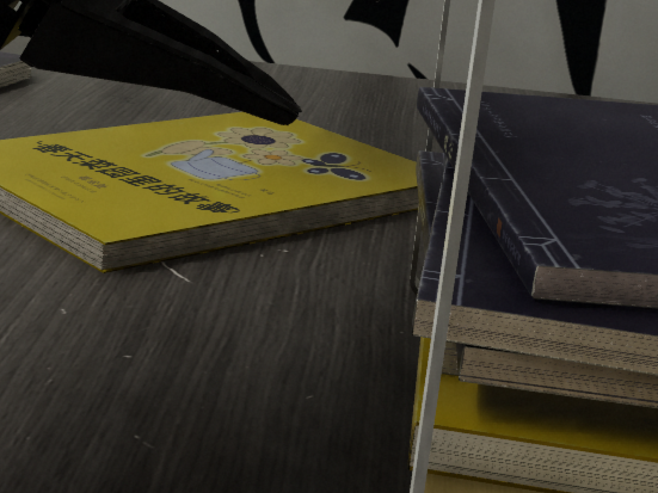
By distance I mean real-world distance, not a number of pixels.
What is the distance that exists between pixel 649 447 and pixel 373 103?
21.41 inches

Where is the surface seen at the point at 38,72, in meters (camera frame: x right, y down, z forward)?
(-0.186, -0.112, 0.828)

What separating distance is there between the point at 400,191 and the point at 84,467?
286mm

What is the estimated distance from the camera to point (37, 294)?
48.0 cm

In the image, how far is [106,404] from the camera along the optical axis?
404mm

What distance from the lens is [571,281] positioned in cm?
30.7

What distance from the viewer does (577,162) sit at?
0.396 metres

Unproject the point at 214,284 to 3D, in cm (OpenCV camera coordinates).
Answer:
(-4.5, 1.5, 50.9)

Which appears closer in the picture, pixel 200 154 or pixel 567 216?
pixel 567 216

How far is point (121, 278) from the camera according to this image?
504 mm

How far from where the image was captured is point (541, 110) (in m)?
0.459

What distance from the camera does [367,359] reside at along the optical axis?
18.05 inches

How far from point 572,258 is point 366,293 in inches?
8.32

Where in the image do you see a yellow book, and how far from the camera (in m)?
(61, 196), 0.551 m

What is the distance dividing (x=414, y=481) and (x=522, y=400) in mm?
97

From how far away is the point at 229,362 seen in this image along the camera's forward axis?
1.455 feet

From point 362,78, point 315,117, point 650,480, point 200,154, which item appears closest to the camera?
point 650,480

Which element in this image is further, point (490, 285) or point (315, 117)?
point (315, 117)
